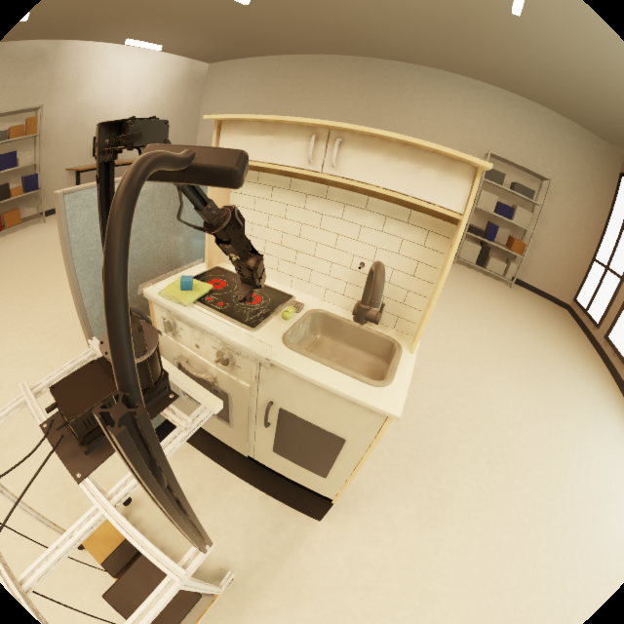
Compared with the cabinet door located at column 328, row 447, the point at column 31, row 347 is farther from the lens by 51.6 centimeters.
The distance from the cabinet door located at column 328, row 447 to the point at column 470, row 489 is 92.2 centimeters.
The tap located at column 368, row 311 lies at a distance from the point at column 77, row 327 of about 173.8 centimeters.
